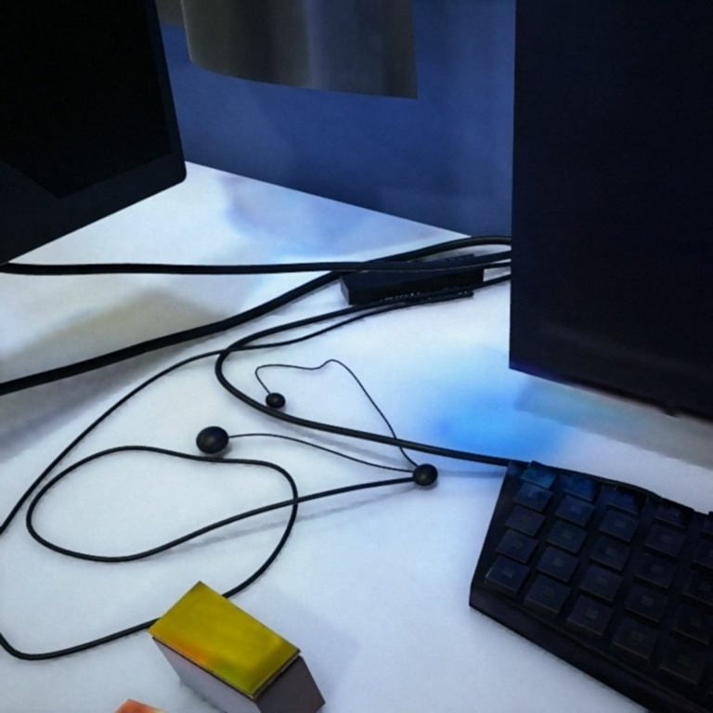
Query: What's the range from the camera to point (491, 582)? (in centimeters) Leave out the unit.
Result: 31.2
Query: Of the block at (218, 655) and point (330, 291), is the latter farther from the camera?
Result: Yes.
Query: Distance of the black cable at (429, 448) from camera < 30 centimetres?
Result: No.
